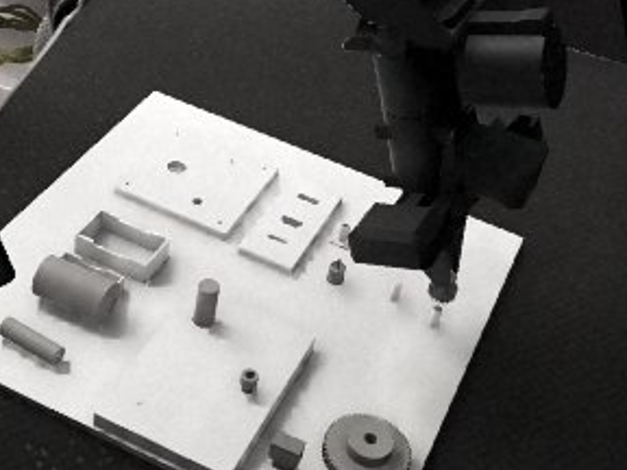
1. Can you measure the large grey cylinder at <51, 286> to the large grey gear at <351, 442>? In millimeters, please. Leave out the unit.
252
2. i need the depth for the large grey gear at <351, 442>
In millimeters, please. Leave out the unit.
785
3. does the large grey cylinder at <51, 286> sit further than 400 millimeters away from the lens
yes
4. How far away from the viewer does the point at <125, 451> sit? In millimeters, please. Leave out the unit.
780
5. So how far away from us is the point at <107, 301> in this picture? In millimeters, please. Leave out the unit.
845
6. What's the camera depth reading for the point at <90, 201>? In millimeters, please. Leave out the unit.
957
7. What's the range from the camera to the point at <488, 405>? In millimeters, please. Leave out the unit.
870
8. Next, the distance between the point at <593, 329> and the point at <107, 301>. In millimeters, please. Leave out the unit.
404
